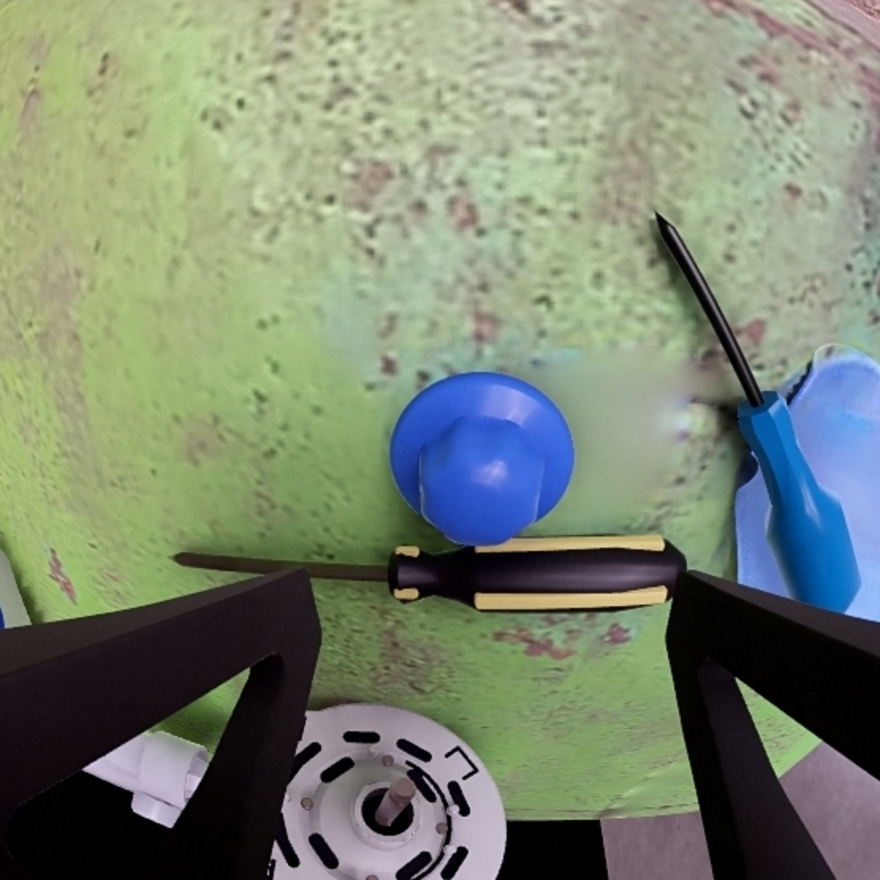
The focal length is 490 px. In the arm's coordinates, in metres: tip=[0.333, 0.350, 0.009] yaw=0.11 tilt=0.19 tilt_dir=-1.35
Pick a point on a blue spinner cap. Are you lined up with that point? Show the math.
Blue spinner cap: pixel (459, 456)
Spot straight below the gripper: (493, 427)
Gap right in the picture ≈ -0.008 m
Gap up in the picture ≈ -0.002 m
Picture right, in the arm's axes = (cos(yaw), sin(yaw)) = (cos(0.11), sin(0.11)) = (0.994, 0.110)
Picture up, in the arm's axes = (-sin(yaw), cos(yaw)) = (-0.110, 0.994)
Move = gap right · picture right + gap up · picture up = -0.008 · (0.994, 0.110) + (-0.002) · (-0.110, 0.994) = (-0.008, -0.003) m
New position = tip + move = (0.333, 0.350) + (-0.008, -0.003) = (0.325, 0.347) m
Length of the move = √((-0.008)² + (-0.003)²) = 0.009 m
Lined up (within 0.02 m)? 0.009 < 0.02, so yes
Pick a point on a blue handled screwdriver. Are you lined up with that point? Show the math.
Blue handled screwdriver: pixel (812, 565)
Spot straight below the gripper: (493, 427)
Gap right in the picture ≈ 0.101 m
Gap up in the picture ≈ -0.038 m
Picture right, in the arm's axes = (cos(yaw), sin(yaw)) = (cos(0.11), sin(0.11)) = (0.994, 0.110)
Picture up, in the arm's axes = (-sin(yaw), cos(yaw)) = (-0.110, 0.994)
Move = gap right · picture right + gap up · picture up = 0.101 · (0.994, 0.110) + (-0.038) · (-0.110, 0.994) = (0.105, -0.027) m
New position = tip + move = (0.333, 0.350) + (0.105, -0.027) = (0.438, 0.323) m
Length of the move = √(0.105² + (-0.027)²) = 0.108 m
Lined up (within 0.02 m)? 0.108 ≥ 0.02, so no
